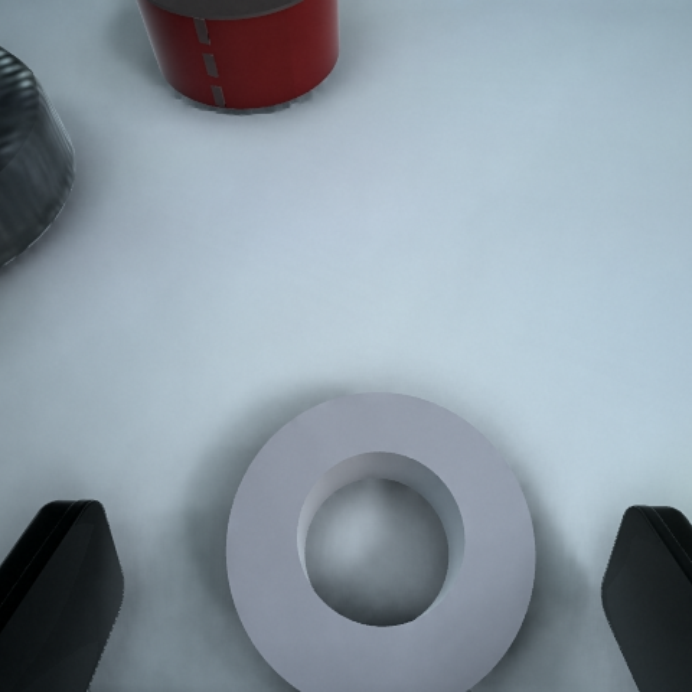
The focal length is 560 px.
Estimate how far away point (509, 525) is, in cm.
8.4
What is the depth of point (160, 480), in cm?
10.4
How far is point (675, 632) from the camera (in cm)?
6.9
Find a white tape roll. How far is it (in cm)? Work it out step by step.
Position in the image: (300, 632)
Edges: (226, 542), (534, 542)
Apparent size = 534 - 226 = 308 px
Real size ≈ 4.6 cm
Distance from the camera = focal length × real size / apparent size = 560 × 4.6 / 308 = 8.4 cm
